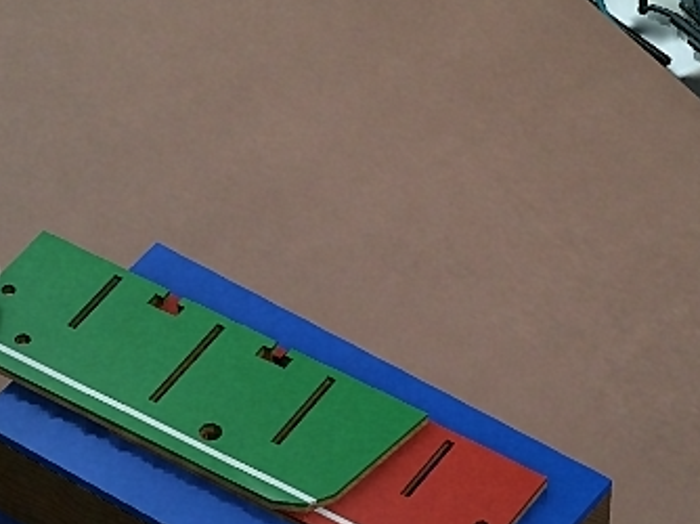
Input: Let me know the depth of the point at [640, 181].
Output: About 2.68 m from the camera.
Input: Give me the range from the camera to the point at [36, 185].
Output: 2.68 m or so.
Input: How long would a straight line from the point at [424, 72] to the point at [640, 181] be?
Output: Looks like 0.17 m.
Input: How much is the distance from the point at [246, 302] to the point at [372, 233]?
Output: roughly 0.21 m
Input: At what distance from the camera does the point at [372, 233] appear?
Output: Roughly 2.64 m.
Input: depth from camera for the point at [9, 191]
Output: Maybe 2.67 m.
